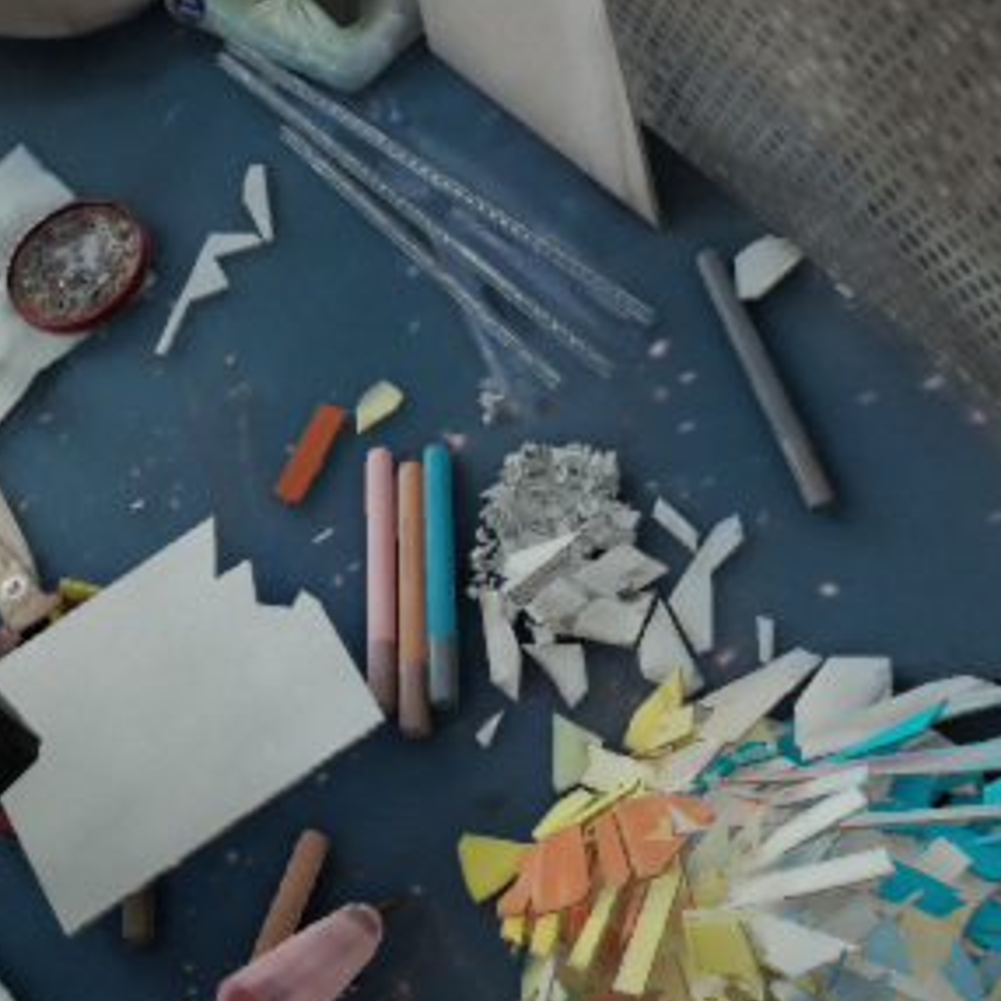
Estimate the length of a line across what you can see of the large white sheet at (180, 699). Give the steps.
Actual span: about 15.2 cm
Opposite edges: (7, 818), (321, 603)
Apparent span = sqrt((321 - 7)^2 + (818 - 603)^2) = 381 px
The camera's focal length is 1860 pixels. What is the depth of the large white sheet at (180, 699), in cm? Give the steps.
Distance from the camera = focal length * actual span / apparent span = 1860 * 15.2 / 381 = 74.2 cm
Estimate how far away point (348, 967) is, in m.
0.68
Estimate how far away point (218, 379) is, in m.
0.86
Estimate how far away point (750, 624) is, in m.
0.75
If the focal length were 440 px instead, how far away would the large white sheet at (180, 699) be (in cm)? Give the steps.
Distance from the camera = focal length * actual span / apparent span = 440 * 15.2 / 381 = 17.6 cm
